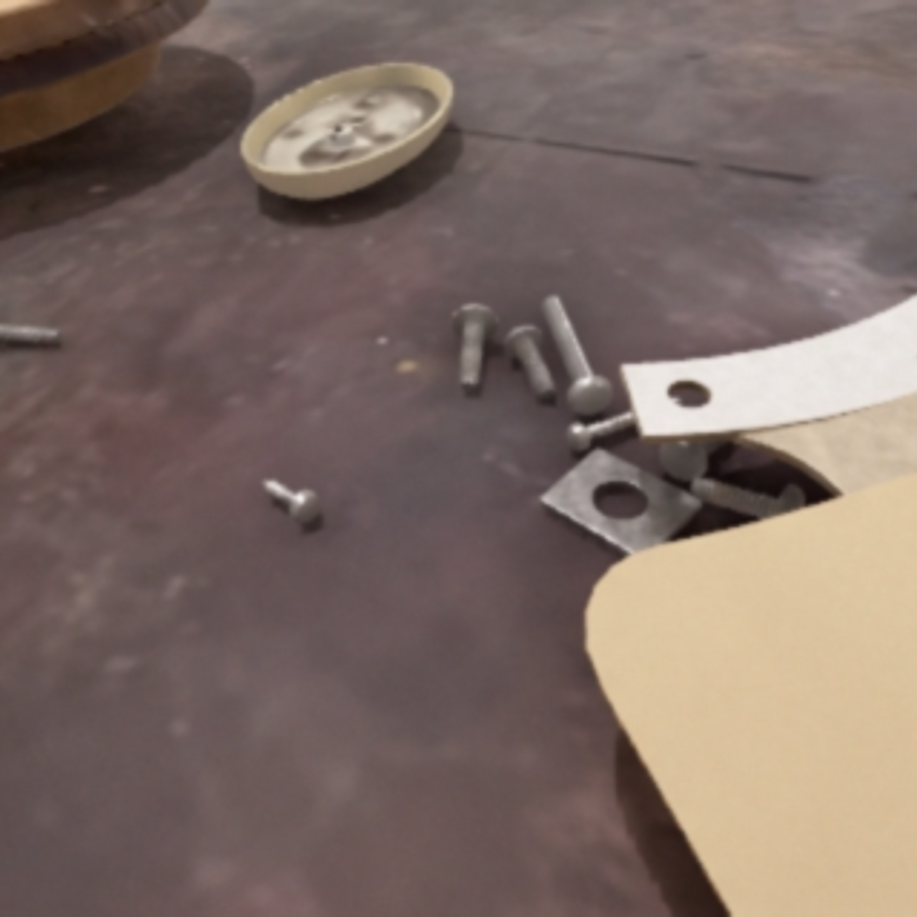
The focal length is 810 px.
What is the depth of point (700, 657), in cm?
9.9
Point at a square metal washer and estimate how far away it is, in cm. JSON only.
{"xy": [631, 531], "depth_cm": 14.0}
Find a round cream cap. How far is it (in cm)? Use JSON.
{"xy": [319, 141], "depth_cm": 26.0}
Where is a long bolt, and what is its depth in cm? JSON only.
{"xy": [588, 385], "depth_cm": 16.0}
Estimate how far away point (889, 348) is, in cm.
13.6
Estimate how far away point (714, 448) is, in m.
0.150
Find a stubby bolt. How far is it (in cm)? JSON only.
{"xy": [522, 339], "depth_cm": 17.6}
